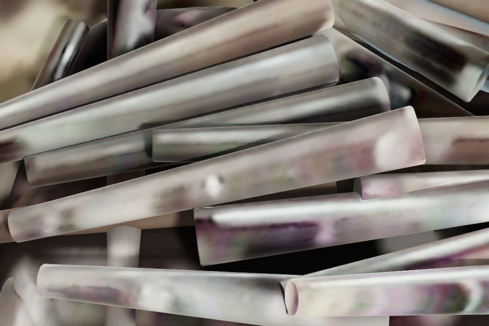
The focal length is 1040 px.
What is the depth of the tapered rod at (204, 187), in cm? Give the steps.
Physical size ≈ 16.8 cm
Edges: (11, 236), (421, 133)
Size in pixels = √((421 - 11)² + (236 - 133)²) = 423 px
Distance from the camera = focal length × physical size / size in pixels = 1040 × 16.8 / 423 = 41.3 cm
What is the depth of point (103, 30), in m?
0.491
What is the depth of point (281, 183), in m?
0.409
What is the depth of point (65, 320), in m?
0.431
